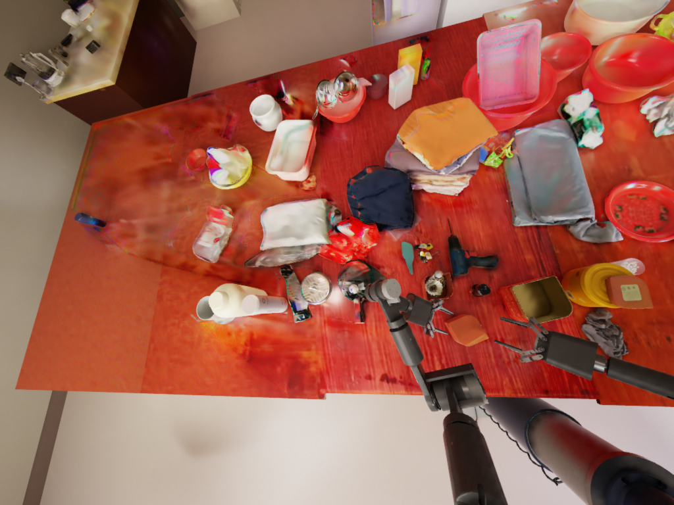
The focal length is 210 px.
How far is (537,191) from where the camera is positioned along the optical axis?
0.850 meters

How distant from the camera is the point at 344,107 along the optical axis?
3.828 feet

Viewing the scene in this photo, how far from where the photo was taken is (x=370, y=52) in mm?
1228

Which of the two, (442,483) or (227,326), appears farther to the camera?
(442,483)

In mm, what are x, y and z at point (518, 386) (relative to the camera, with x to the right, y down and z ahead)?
(621, 461, 736)

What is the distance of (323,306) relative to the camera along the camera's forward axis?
935 millimetres

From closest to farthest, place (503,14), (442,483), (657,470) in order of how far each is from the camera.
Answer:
1. (657,470)
2. (503,14)
3. (442,483)

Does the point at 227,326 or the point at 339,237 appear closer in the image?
the point at 339,237

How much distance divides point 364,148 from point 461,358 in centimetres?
101.0

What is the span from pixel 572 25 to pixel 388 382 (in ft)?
5.753

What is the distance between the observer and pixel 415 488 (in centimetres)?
132.4

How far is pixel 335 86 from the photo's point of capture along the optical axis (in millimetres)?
1075

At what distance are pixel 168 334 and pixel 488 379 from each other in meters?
1.390

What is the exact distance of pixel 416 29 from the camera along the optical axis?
4.661 feet

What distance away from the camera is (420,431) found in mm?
1388

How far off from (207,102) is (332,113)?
2.884 ft

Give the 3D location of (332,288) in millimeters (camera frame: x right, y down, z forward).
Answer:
(-19, 158, 946)

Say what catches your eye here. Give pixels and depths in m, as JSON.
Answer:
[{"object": "plastic container", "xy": [518, 73], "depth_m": 0.893}, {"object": "orange-brown container", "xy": [469, 334], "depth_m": 0.748}, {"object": "folded gray bag", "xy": [539, 194], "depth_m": 0.844}, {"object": "red plastic bag", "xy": [362, 235], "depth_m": 0.894}]
